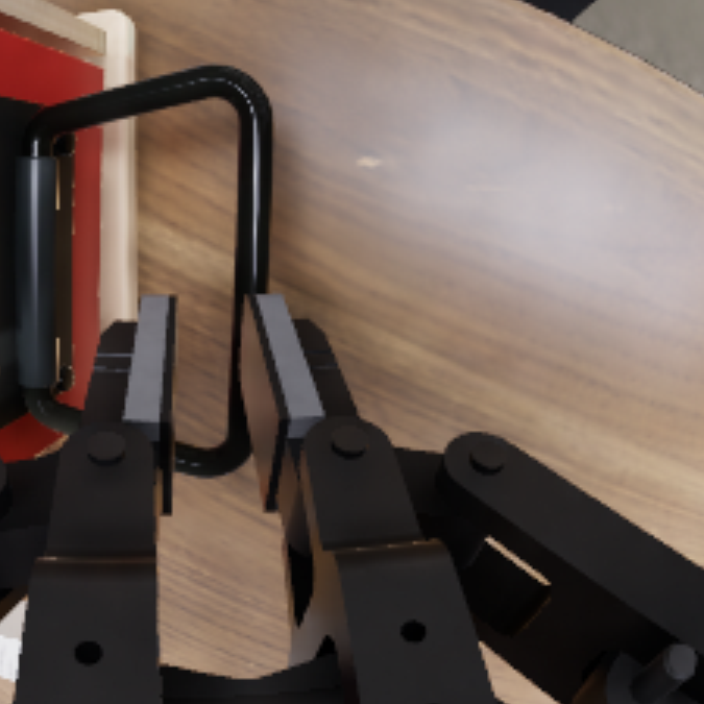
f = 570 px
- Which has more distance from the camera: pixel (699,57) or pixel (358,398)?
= pixel (699,57)
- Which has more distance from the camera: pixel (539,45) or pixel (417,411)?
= pixel (417,411)
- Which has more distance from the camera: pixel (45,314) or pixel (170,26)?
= pixel (170,26)
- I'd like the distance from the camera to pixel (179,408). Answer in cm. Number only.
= 18.9
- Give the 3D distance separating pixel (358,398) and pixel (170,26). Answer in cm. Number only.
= 13.3
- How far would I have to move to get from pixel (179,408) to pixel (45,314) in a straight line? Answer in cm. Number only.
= 7.4
